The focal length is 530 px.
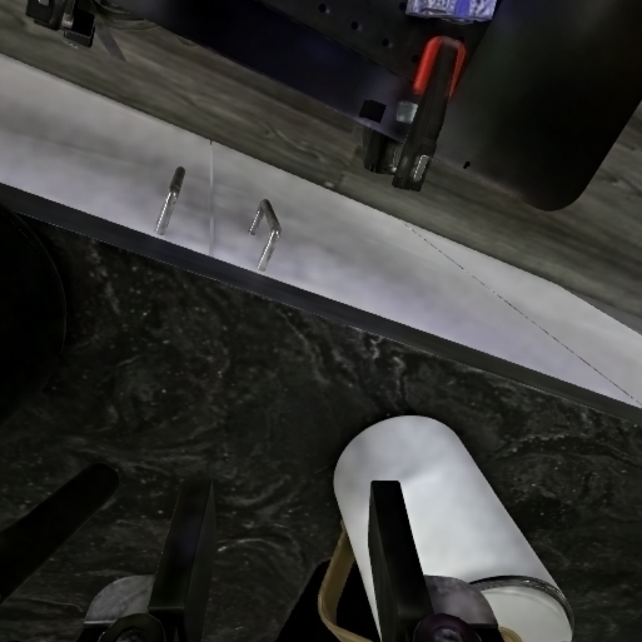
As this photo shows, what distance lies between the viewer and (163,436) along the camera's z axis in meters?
0.334

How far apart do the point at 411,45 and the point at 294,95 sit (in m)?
0.747

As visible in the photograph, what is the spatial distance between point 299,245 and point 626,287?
3.993 ft

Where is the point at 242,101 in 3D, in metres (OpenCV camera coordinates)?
(-0.162, -0.448, 1.042)

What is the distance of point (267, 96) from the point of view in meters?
1.047

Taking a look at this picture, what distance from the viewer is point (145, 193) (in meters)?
0.454

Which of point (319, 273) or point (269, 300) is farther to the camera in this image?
point (319, 273)

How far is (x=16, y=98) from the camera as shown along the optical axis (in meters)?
0.597

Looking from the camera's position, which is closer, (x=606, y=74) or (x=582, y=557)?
(x=606, y=74)

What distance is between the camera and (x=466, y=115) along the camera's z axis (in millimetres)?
414

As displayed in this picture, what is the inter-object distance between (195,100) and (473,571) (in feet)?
3.300

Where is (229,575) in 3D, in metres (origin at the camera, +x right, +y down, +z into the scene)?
(-0.068, 0.186, 0.395)

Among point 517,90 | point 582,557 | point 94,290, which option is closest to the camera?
point 94,290

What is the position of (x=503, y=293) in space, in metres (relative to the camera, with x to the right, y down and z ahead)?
(0.281, -0.044, 0.826)

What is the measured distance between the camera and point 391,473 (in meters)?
0.316

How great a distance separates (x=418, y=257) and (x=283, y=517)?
509 mm

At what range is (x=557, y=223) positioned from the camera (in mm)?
1302

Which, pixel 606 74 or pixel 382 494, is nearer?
pixel 382 494

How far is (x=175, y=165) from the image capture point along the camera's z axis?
2.076 ft

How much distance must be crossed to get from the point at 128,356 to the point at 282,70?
9.05 inches

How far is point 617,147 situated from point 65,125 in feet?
3.961

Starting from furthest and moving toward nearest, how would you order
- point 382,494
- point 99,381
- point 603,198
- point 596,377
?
point 603,198
point 596,377
point 99,381
point 382,494

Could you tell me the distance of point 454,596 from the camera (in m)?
0.107
